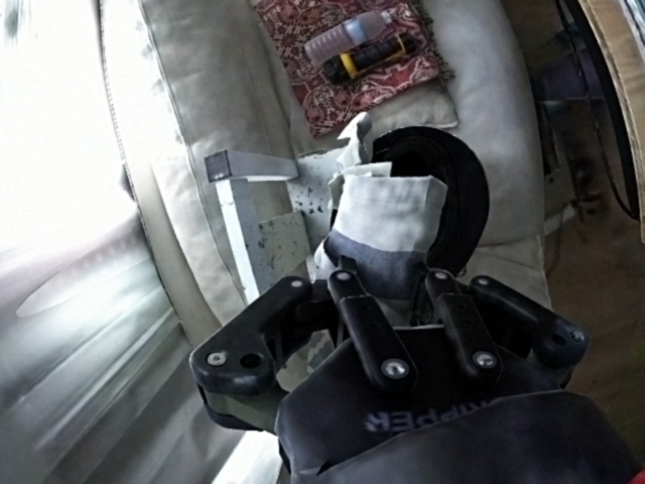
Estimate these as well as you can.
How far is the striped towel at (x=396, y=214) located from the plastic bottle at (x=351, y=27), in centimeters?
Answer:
~59.4 centimeters.
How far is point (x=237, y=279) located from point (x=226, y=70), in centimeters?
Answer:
~41.5 centimeters.
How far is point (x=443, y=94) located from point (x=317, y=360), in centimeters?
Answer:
~70.5 centimeters.
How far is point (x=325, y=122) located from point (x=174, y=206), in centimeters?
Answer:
~37.2 centimeters.
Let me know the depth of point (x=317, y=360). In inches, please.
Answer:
~29.1 inches.
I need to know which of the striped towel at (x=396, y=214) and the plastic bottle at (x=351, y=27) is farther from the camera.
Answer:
The plastic bottle.
